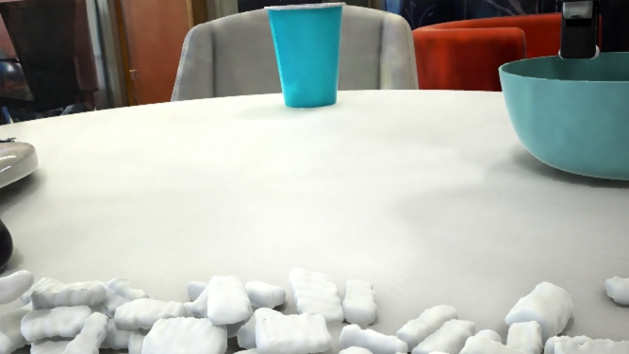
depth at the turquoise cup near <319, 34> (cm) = 73.5
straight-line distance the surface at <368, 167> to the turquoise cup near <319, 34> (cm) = 29.3
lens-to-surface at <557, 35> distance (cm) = 224.7
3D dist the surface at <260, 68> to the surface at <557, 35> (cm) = 124.1
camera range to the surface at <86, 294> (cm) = 25.2
